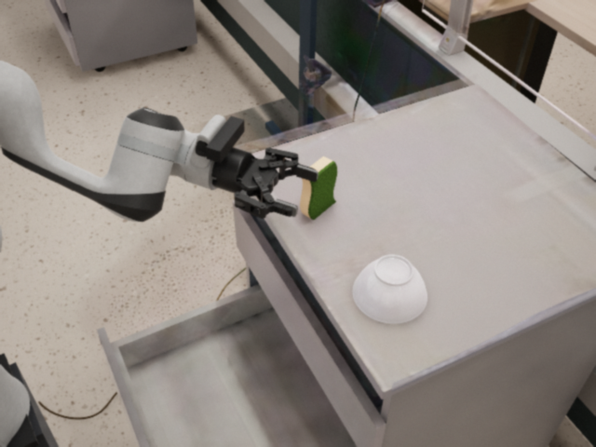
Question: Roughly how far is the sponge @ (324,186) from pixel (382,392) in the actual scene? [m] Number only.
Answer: 0.40

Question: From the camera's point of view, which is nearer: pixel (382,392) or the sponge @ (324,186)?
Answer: pixel (382,392)

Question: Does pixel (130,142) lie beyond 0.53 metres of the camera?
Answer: Yep

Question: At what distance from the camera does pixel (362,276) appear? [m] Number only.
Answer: 1.15

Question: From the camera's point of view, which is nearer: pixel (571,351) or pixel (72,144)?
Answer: pixel (571,351)

